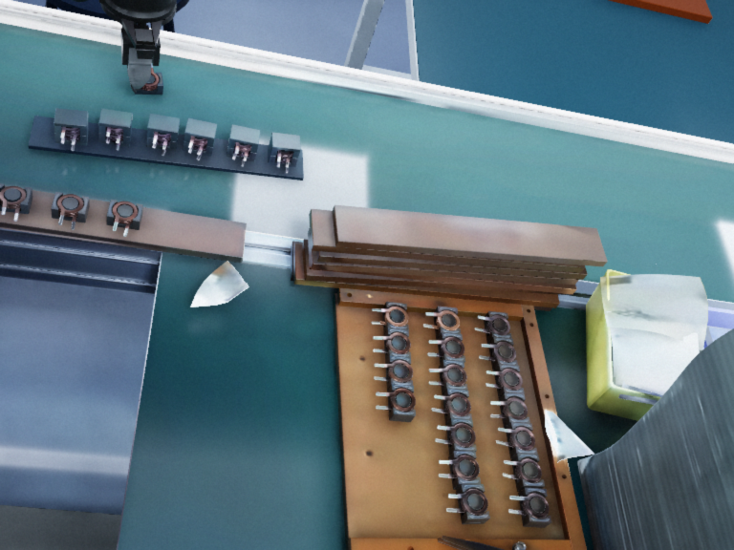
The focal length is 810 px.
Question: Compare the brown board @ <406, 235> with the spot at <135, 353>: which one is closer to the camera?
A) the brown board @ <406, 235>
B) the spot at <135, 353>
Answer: A) the brown board @ <406, 235>

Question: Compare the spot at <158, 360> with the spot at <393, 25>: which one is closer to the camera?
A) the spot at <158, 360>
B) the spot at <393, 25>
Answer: A) the spot at <158, 360>

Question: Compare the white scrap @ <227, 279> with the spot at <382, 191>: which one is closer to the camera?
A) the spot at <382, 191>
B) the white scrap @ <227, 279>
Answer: B) the white scrap @ <227, 279>

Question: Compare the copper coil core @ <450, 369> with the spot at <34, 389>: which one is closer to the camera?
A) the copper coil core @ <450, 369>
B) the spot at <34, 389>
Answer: A) the copper coil core @ <450, 369>

